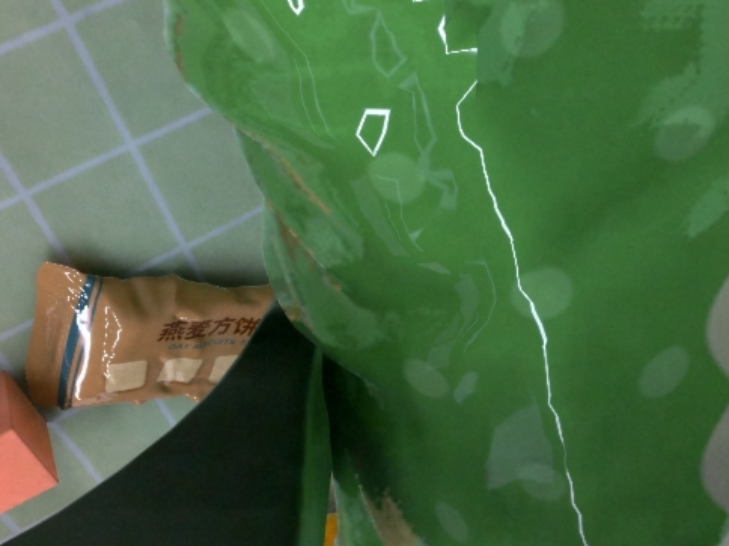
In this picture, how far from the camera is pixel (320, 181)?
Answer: I'd estimate 58 mm.
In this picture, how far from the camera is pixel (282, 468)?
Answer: I'd estimate 70 mm.
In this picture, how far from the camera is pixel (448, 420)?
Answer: I'd estimate 68 mm.
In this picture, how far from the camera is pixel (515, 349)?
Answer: I'd estimate 59 mm.
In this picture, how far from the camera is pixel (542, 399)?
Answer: I'd estimate 62 mm.
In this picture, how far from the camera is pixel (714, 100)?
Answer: I'd estimate 52 mm.
